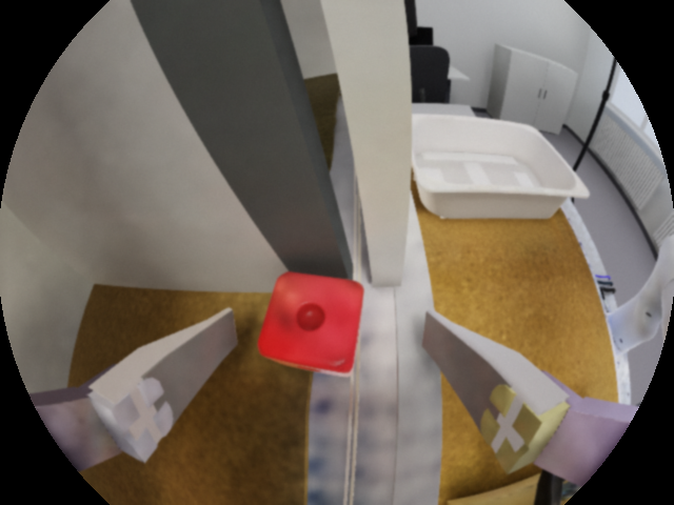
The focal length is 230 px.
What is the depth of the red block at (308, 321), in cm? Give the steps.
Actual span ≈ 3.5 cm
Edge pixels: (265, 314), (360, 330)
Span in pixels = √((360 − 265)² + (330 − 314)²) = 96 px
Depth = focal length × actual span / span in pixels = 230 × 3.5 / 96 = 8.4 cm
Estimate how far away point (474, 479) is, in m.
0.178
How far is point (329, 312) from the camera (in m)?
0.082
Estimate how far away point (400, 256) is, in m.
0.095
